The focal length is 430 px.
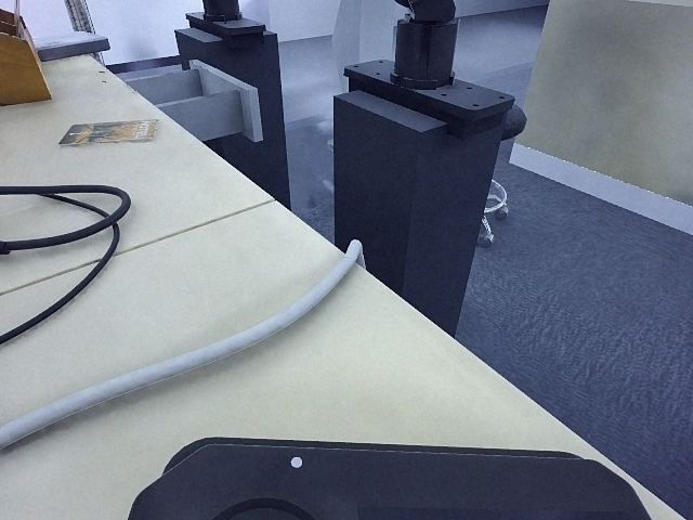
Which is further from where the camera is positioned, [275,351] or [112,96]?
[112,96]

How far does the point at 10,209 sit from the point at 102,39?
53.3 cm

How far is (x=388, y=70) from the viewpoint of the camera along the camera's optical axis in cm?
50.6

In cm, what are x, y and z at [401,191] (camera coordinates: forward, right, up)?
(46.4, 5.9, 7.4)

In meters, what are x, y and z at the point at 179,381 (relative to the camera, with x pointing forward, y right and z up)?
(0.197, -0.076, -0.056)

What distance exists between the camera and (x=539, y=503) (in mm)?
119

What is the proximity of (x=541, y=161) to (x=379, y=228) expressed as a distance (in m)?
1.746

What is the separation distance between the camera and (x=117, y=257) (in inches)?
10.68

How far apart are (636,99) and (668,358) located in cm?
99.3

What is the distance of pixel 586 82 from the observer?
171.4cm

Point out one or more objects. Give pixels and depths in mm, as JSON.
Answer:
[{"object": "yellow card", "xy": [89, 130], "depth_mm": 433}, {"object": "flat box", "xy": [53, 48], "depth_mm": 658}, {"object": "power cord", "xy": [38, 418], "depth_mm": 172}]

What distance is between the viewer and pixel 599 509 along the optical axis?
0.121m

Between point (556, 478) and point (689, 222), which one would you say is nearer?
point (556, 478)

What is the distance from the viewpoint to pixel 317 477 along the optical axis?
114 mm

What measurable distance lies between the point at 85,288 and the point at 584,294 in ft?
4.665

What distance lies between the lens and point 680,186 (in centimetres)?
159.3

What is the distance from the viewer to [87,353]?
8.26 inches

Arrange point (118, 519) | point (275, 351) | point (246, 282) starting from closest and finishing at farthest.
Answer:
point (118, 519)
point (275, 351)
point (246, 282)
